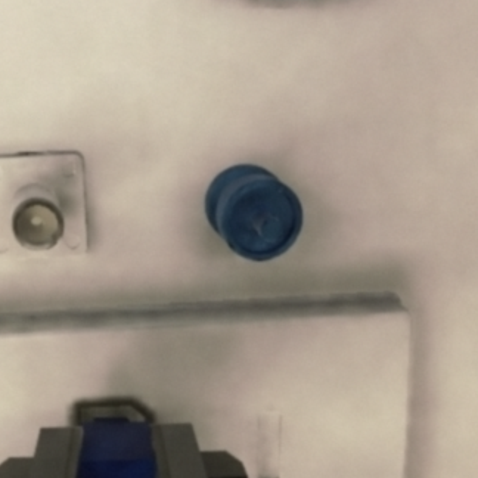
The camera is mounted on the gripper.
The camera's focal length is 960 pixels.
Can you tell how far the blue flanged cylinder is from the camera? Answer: 5.8 in
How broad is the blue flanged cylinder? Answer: 0.5 in
